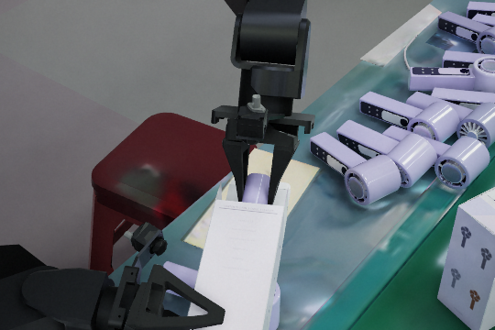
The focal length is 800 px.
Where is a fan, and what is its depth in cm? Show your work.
Location: (435, 124)
Edges: (364, 95), (457, 127)
Apparent size = sqrt((457 - 364)**2 + (127 - 95)**2) = 98 px
Real size ~ 15.7 cm
Distance from the camera = focal length * real size / apparent size = 800 * 15.7 / 98 = 128.2 cm
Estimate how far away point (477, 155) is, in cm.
113.2
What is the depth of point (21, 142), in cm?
247.5
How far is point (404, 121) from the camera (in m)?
1.235
